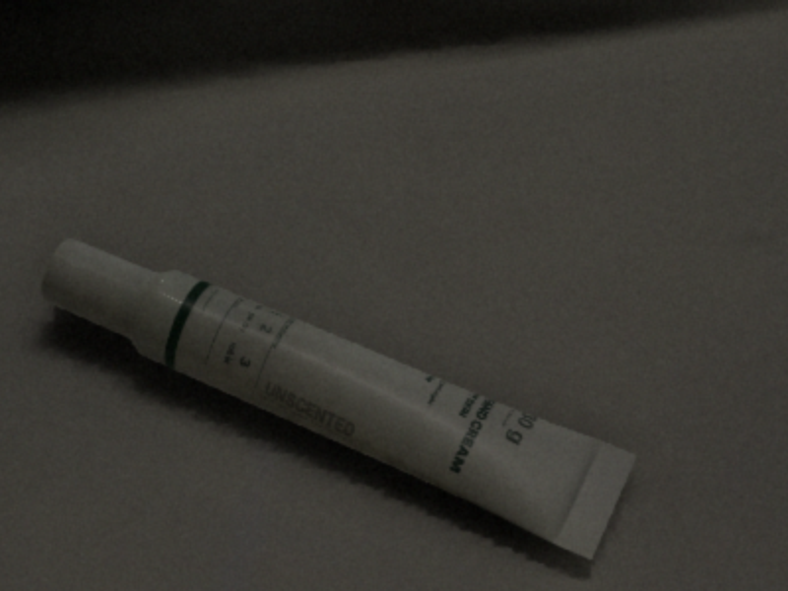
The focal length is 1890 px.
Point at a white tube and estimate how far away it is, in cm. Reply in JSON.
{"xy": [448, 430], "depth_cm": 42.5}
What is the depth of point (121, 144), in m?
0.505
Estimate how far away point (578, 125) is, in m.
0.521
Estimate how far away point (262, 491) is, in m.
0.430
